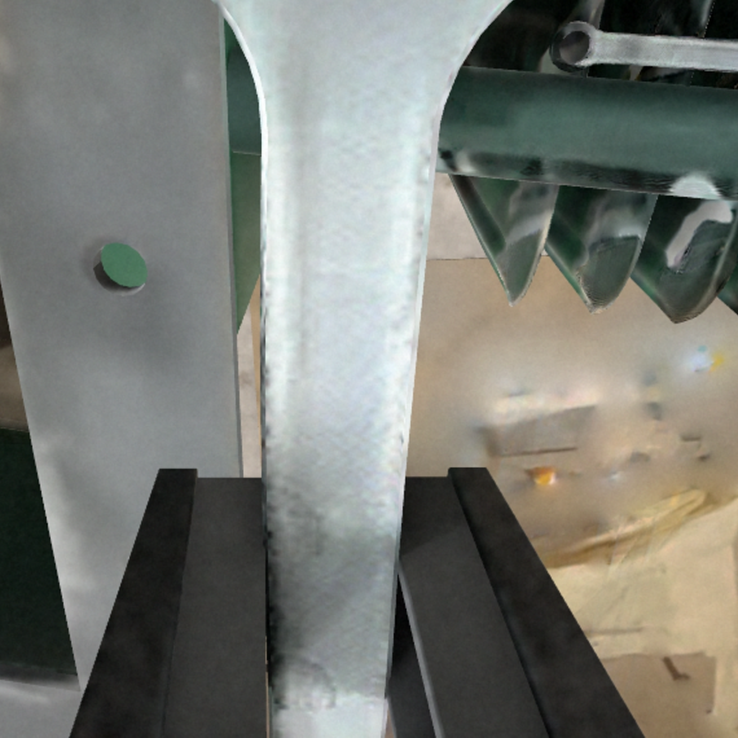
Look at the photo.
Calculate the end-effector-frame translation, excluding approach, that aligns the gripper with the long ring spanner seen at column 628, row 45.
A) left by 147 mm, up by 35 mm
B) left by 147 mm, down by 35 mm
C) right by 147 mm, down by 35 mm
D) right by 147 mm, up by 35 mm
D) right by 147 mm, up by 35 mm
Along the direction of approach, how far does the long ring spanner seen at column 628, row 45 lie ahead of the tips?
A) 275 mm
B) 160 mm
A) 275 mm
